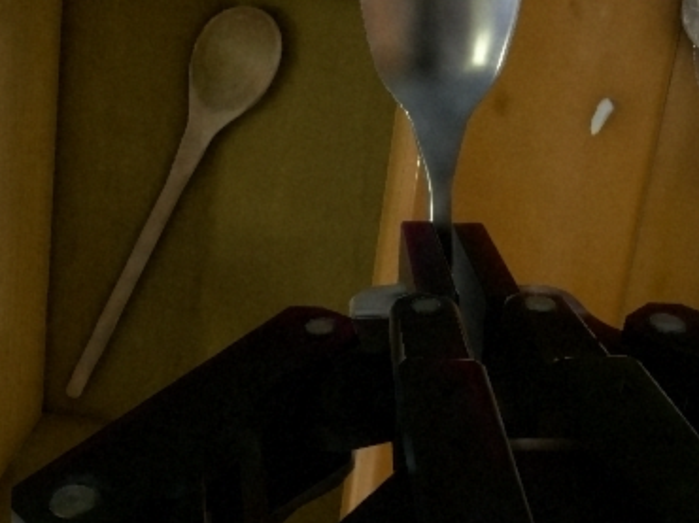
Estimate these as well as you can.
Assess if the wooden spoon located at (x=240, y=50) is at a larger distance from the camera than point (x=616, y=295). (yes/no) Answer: yes
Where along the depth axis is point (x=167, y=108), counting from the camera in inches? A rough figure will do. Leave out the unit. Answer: 20
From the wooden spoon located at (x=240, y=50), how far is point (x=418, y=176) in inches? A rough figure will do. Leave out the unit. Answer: 10
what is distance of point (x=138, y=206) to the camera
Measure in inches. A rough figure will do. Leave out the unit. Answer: 21
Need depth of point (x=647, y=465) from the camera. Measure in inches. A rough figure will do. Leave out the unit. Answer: 4
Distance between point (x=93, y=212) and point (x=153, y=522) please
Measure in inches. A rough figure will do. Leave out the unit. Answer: 18
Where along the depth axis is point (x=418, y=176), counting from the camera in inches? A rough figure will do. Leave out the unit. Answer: 11
